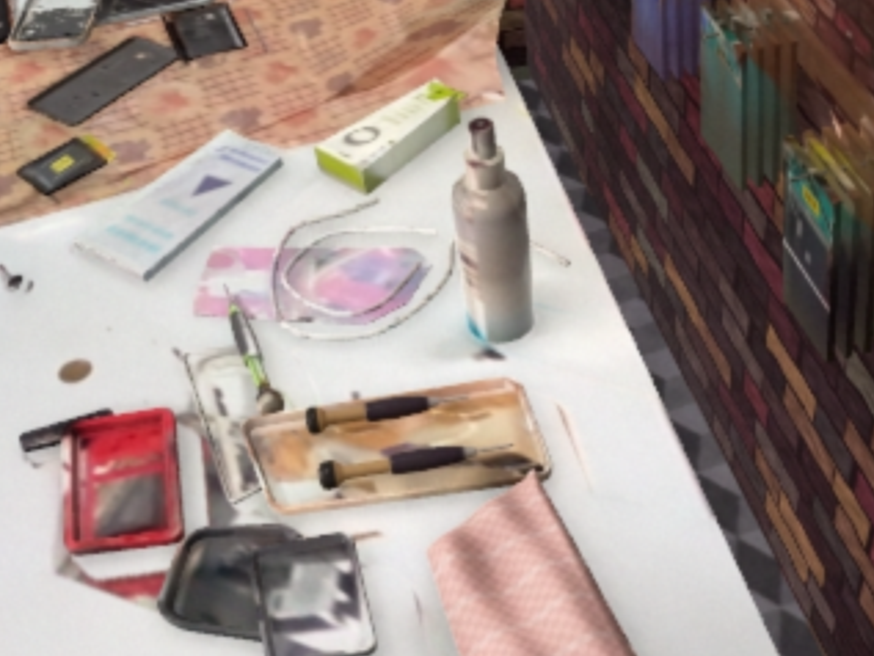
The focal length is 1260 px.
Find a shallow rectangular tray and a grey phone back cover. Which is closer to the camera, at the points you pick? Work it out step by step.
Shallow rectangular tray: at (285, 475), depth ≈ 81.0 cm
Grey phone back cover: at (75, 95), depth ≈ 112.5 cm
Compare the depths: 81.0 < 112.5
Closer to the camera: shallow rectangular tray
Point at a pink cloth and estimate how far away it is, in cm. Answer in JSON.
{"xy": [566, 649], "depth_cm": 68.9}
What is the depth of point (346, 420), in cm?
83.0
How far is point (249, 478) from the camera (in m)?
0.81
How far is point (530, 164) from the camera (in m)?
1.04
